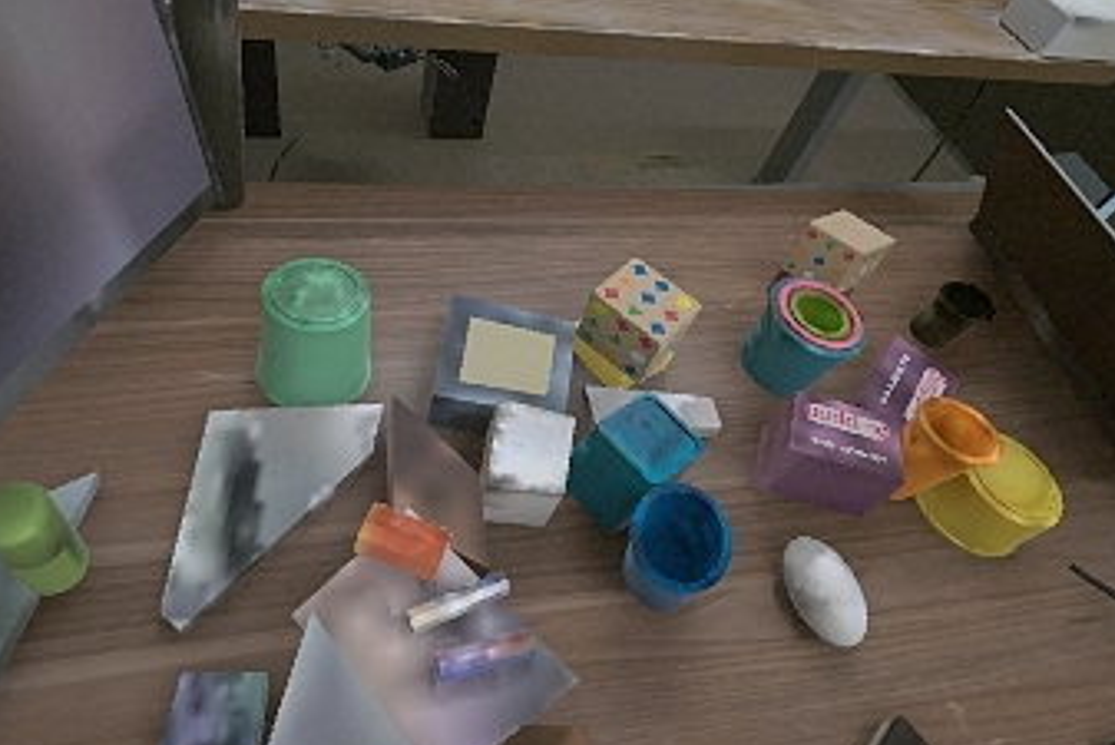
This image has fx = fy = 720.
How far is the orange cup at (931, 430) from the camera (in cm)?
49.8
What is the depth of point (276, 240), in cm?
58.5
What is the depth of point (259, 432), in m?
0.47
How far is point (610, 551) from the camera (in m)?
0.48
